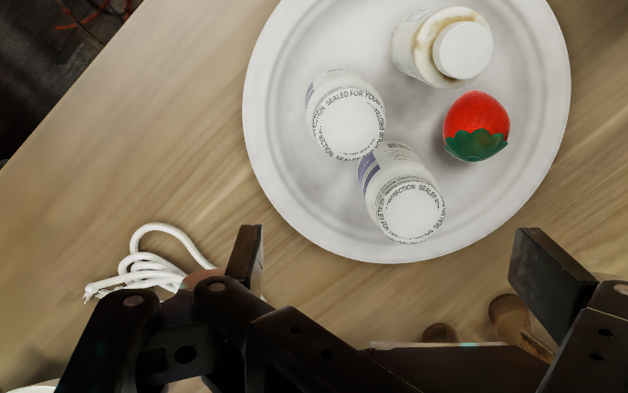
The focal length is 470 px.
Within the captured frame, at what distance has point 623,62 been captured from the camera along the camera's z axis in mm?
330

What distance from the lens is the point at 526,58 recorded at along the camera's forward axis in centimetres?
31.6

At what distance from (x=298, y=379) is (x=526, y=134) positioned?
301 mm

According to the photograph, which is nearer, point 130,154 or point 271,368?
point 271,368

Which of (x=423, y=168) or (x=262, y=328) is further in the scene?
(x=423, y=168)

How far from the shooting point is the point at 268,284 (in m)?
0.384

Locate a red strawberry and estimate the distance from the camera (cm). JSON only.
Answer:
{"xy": [476, 122], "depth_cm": 29.6}

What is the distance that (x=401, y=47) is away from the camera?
0.924 ft

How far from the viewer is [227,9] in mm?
310

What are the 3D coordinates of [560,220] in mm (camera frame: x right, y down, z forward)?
(192, 19, 371)

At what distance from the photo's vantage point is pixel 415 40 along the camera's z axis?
9.80 inches

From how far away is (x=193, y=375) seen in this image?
0.113m

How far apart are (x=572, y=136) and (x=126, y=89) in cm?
32.0

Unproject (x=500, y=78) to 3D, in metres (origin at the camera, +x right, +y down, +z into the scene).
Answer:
(0.129, -0.081, 0.329)

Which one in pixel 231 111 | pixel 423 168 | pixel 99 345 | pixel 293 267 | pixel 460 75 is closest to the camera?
pixel 99 345

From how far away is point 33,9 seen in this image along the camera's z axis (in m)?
1.274

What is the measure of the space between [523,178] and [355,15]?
0.533 feet

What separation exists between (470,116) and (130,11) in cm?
122.1
